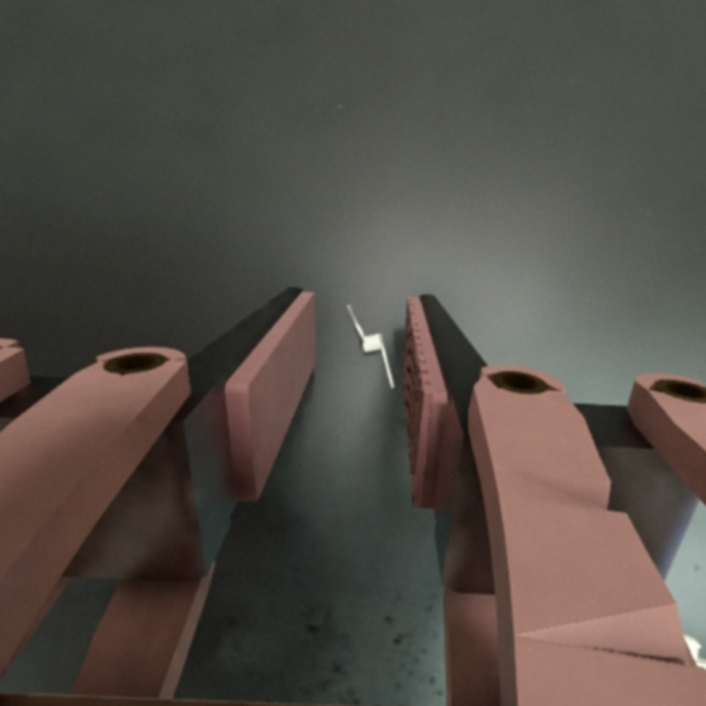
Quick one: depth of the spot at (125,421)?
3.6 cm
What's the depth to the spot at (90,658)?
4.4 cm
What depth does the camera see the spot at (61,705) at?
2.0 cm
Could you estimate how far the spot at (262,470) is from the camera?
6.6 cm
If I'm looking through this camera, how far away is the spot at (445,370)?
6.2 cm
